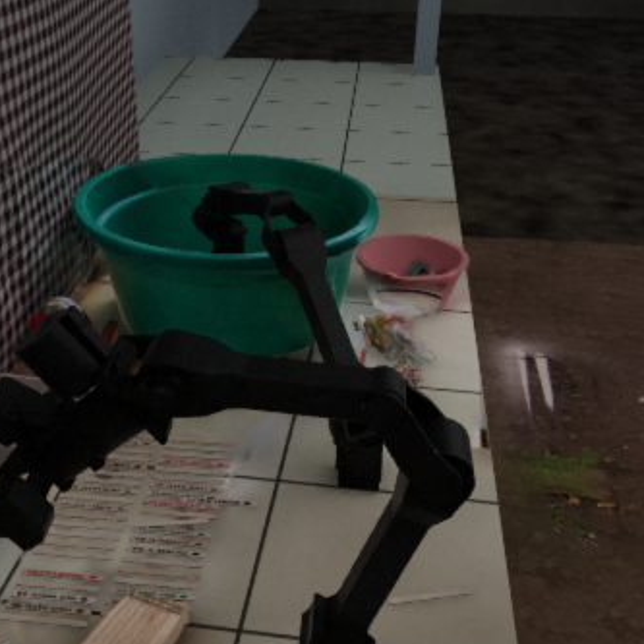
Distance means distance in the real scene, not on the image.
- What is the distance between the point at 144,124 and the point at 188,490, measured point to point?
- 6 feet
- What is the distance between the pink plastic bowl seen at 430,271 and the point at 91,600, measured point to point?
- 4 feet
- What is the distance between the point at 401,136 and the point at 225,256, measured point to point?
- 5 feet
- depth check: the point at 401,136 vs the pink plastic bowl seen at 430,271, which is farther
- The point at 401,136
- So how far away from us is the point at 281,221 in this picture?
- 7 feet
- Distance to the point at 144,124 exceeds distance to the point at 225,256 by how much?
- 5 feet
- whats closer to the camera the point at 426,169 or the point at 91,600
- The point at 91,600
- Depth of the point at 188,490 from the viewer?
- 5 feet
